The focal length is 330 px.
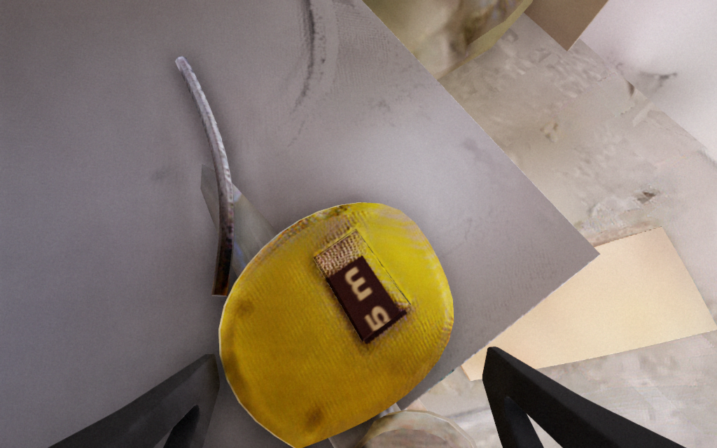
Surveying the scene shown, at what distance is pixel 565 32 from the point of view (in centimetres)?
80.4

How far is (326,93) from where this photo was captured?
17.0cm

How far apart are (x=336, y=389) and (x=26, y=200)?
153 millimetres

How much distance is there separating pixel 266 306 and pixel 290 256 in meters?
0.017

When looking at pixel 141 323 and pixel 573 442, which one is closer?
pixel 573 442

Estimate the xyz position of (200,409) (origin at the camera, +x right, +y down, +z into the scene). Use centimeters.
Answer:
(-4.6, 5.4, 9.6)

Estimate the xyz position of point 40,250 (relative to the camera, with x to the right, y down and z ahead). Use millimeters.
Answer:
(-131, 11, 135)

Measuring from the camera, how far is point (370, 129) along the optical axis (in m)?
0.168

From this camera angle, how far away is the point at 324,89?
6.70 inches

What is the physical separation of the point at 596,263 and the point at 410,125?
25.65 inches

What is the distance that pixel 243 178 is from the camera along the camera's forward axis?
0.153 metres

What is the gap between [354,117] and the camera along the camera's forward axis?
6.64 inches

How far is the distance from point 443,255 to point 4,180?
0.197m

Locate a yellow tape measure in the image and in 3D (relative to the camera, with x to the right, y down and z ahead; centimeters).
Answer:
(325,346), at (-1.0, 3.9, 10.4)

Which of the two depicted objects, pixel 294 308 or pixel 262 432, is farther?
pixel 262 432

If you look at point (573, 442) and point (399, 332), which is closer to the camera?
point (573, 442)

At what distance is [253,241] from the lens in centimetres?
14.1

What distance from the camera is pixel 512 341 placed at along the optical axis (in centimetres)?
58.6
